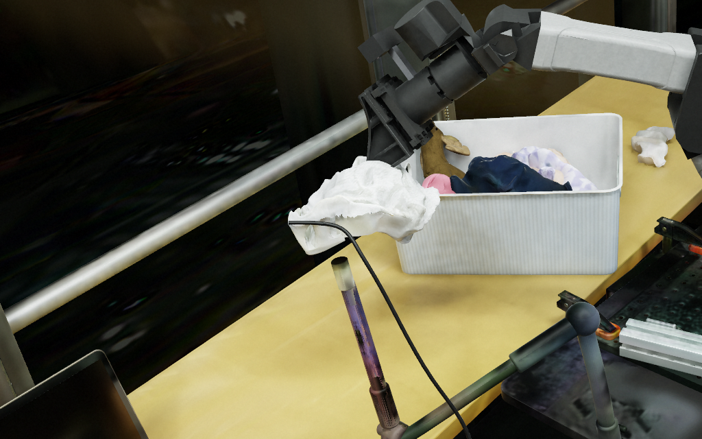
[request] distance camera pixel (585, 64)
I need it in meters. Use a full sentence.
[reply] The distance from the camera to pixel (585, 64) is 1.09 meters.
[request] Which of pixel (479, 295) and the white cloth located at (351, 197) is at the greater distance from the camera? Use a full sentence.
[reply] Of pixel (479, 295) and the white cloth located at (351, 197), the more remote from the camera is pixel (479, 295).
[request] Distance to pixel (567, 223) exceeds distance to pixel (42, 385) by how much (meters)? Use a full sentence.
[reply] Pixel (567, 223) is more remote from the camera than pixel (42, 385) by 0.32 meters.
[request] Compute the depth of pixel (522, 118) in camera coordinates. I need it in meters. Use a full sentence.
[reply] In camera coordinates, pixel (522, 118) has a depth of 1.68 meters.
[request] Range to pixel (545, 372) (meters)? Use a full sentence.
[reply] Along the camera's viewing axis, pixel (545, 372) is 1.28 meters out.
